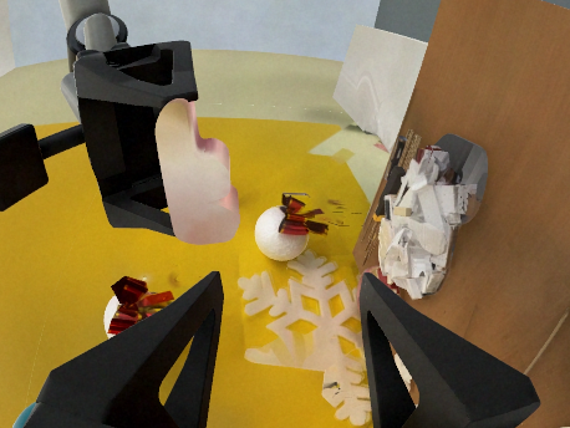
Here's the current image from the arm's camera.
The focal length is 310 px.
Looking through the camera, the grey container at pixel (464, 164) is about 28.0 cm away.
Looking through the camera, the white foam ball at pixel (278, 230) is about 51.7 cm away.
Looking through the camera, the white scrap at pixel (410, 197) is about 34.4 cm away.
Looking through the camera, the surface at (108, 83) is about 11.2 cm away.
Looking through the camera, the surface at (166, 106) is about 9.7 cm away.
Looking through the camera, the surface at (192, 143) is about 10.7 cm away.
